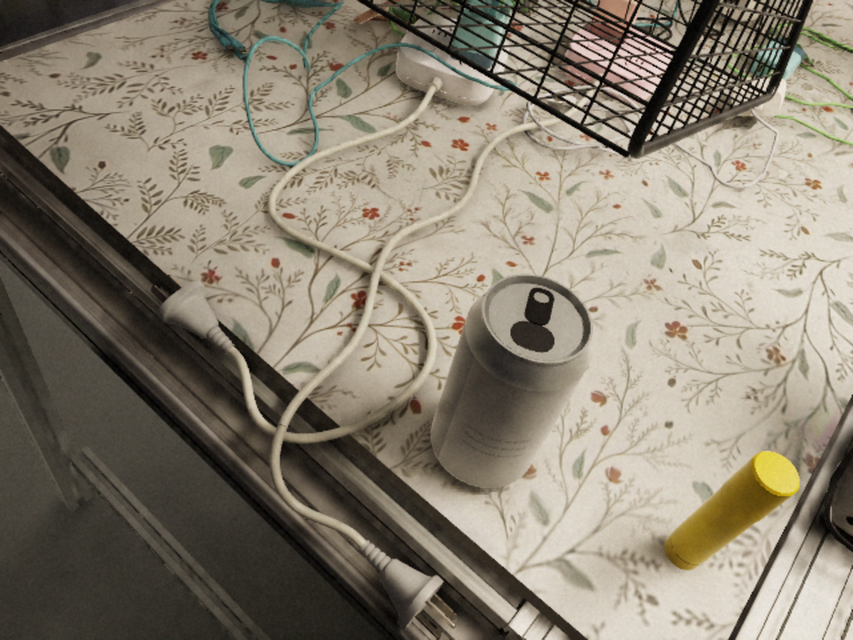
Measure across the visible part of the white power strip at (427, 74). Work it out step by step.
Real size: about 9.1 cm
Opposite edges: (397, 59), (483, 102)
Size in pixels = sqrt((483 - 397)^2 + (102 - 59)^2) = 96 px
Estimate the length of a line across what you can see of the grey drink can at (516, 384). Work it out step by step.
Real size: about 6.3 cm
Opposite edges: (454, 353), (563, 408)
Size in pixels = sqrt((563 - 454)^2 + (408 - 353)^2) = 122 px
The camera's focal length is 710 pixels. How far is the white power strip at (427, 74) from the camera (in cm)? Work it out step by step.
Depth = focal length * real size / size in pixels = 710 * 9.1 / 96 = 67.3 cm
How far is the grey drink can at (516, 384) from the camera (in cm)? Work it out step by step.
Depth = focal length * real size / size in pixels = 710 * 6.3 / 122 = 36.7 cm
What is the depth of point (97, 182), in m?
0.536
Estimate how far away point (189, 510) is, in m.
1.162
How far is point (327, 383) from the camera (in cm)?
45.8
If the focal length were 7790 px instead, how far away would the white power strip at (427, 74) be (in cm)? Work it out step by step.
Depth = focal length * real size / size in pixels = 7790 * 9.1 / 96 = 738.4 cm
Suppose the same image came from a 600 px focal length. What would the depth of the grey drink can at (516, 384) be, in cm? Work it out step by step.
Depth = focal length * real size / size in pixels = 600 * 6.3 / 122 = 31.0 cm
